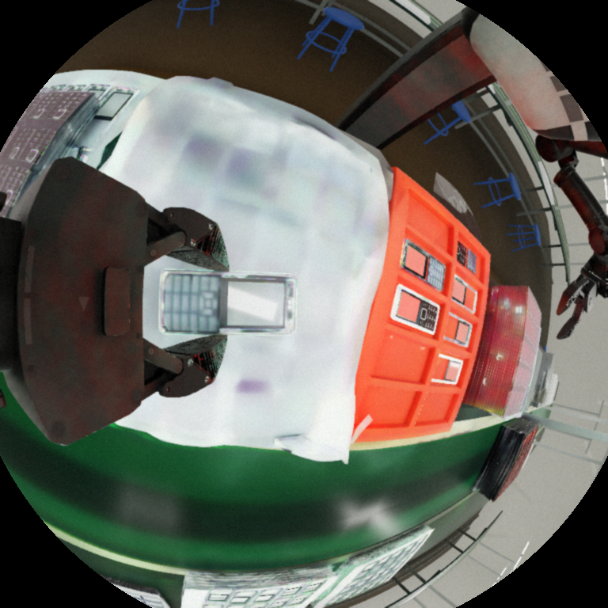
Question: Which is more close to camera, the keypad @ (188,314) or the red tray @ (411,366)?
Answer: The keypad

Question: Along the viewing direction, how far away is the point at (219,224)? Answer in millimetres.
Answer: 231 millimeters

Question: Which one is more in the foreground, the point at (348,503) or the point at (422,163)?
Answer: The point at (348,503)

